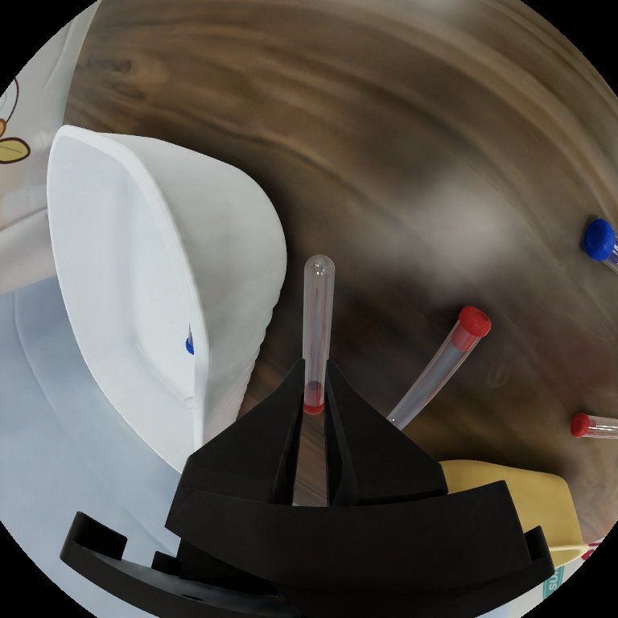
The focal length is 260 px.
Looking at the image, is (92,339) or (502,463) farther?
(92,339)

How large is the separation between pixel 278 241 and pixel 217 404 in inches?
2.94

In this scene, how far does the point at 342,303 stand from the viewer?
0.113 m

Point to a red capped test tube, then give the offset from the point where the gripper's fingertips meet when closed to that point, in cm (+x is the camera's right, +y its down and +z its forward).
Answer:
[315, 363], offset (0.0, -0.5, -0.9)

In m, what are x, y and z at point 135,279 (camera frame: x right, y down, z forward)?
(-0.144, -0.024, 0.180)

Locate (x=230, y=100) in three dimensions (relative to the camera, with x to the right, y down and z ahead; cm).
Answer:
(-3.7, -9.8, 9.0)

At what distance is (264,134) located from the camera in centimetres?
9.3

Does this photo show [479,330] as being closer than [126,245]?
Yes

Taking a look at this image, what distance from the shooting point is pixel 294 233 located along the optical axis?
10.8 centimetres

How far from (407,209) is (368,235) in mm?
18

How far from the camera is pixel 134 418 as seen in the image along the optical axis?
0.193 meters

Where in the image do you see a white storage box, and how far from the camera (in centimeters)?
(195, 257), 5.6 centimeters

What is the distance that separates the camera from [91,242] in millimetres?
136

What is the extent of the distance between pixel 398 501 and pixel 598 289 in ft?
0.369

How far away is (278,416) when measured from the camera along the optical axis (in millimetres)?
64

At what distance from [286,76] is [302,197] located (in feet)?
0.184

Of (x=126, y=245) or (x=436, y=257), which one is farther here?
(x=126, y=245)

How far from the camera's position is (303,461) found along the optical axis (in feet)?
0.629

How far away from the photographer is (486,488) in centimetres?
3.5
